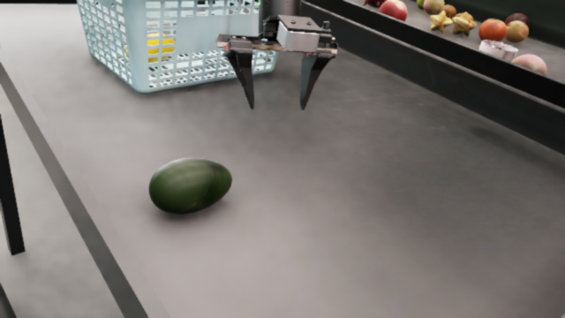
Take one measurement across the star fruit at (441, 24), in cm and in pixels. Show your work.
True span ≈ 6.4 cm
Edges: (441, 11), (441, 33)
Apparent span = 33 - 11 = 22 px
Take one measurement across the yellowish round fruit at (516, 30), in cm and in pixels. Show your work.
True span ≈ 6.6 cm
Edges: (516, 21), (516, 43)
Apparent span = 43 - 21 = 22 px
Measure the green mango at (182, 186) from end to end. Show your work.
True span ≈ 9.5 cm
Edges: (149, 186), (231, 186)
Apparent span = 231 - 149 = 82 px
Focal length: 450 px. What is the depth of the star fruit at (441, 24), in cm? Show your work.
Depth = focal length * true span / apparent span = 450 * 6.4 / 22 = 130.9 cm
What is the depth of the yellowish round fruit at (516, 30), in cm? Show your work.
Depth = focal length * true span / apparent span = 450 * 6.6 / 22 = 135.0 cm
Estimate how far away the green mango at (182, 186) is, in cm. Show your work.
Depth = focal length * true span / apparent span = 450 * 9.5 / 82 = 52.1 cm
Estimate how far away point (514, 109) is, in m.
0.913
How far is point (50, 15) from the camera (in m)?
1.102
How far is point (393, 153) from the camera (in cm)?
75.2
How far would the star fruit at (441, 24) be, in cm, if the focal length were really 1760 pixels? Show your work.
Depth = focal length * true span / apparent span = 1760 * 6.4 / 22 = 512.0 cm
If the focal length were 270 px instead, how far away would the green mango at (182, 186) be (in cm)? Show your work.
Depth = focal length * true span / apparent span = 270 * 9.5 / 82 = 31.3 cm
